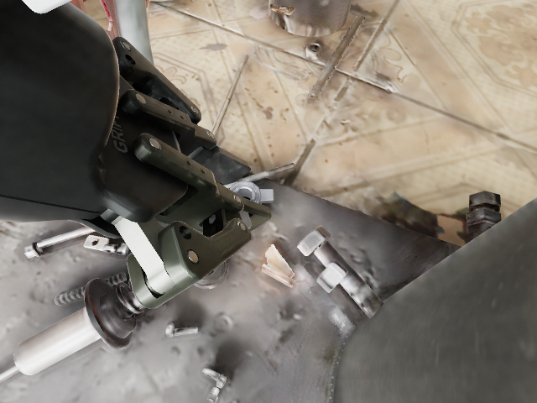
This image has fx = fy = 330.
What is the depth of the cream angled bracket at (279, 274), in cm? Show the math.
Physical span ≈ 2.5 cm
Edge pixels: (265, 254), (288, 286)
Apparent span = √((288 - 265)² + (286 - 254)²) = 39 px
Depth = focal length · physical span / apparent span = 330 · 2.5 / 39 = 21.2 cm
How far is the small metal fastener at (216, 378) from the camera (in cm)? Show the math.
Physical span ≈ 1.4 cm
Edge pixels: (202, 371), (224, 382)
Apparent span = √((224 - 202)² + (382 - 371)²) = 25 px
Depth = focal length · physical span / apparent span = 330 · 1.4 / 25 = 18.5 cm
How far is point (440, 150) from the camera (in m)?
0.274
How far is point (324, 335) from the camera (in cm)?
19.6
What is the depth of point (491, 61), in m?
0.330
